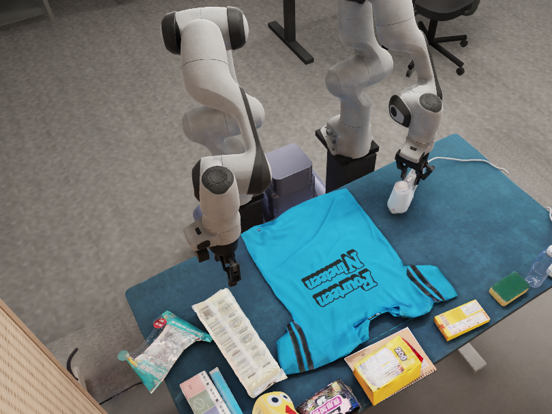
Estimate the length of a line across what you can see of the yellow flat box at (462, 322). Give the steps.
Actual span: about 7.6 cm
Endpoints: (456, 307), (467, 331)
Span in pixels = sqrt((467 - 456)^2 + (331 - 307)^2) = 26 px
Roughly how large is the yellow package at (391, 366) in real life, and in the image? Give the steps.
Actual span: about 18.1 cm
Endpoints: (361, 386), (416, 350)
Span in pixels = sqrt((416 - 361)^2 + (386 - 350)^2) = 66 px
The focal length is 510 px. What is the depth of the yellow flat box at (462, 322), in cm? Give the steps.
Distance from the camera = focal length * actual span / span in pixels = 510 * 7.6 / 26 = 149.1 cm
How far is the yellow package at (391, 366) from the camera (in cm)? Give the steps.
Distance from the camera = focal length * actual span / span in pixels = 510 * 18.1 / 66 = 139.9 cm
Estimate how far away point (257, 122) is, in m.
1.556
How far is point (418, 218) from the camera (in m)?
1.765
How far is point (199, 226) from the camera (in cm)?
117.4
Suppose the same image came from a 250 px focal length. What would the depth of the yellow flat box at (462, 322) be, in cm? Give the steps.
Distance from the camera = focal length * actual span / span in pixels = 250 * 7.6 / 26 = 73.1 cm
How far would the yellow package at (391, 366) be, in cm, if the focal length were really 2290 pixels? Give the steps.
Distance from the camera = focal length * actual span / span in pixels = 2290 * 18.1 / 66 = 628.0 cm
